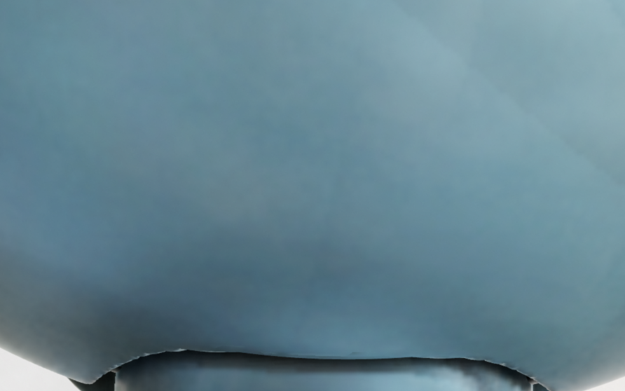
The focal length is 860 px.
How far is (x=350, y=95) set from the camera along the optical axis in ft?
0.150

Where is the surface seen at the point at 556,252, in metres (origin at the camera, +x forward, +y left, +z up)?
(0.050, -0.014, -0.003)

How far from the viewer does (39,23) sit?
0.152ft

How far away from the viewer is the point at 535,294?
52 millimetres

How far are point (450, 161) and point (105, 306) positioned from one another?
0.92 inches

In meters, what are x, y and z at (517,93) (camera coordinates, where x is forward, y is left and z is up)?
(0.046, -0.011, 0.006)

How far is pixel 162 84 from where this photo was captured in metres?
0.046

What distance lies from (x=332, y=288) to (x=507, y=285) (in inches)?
0.41

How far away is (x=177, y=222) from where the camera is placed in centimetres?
4.9

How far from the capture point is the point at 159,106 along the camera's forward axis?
47 millimetres

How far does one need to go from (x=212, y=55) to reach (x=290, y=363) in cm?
2.2

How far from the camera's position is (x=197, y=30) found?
4.5 centimetres

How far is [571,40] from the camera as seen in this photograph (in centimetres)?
4.5

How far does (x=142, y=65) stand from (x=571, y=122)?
24 mm

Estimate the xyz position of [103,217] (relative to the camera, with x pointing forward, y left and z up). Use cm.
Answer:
(5.0, 1.2, -0.1)

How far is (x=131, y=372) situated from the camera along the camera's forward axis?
0.062 m
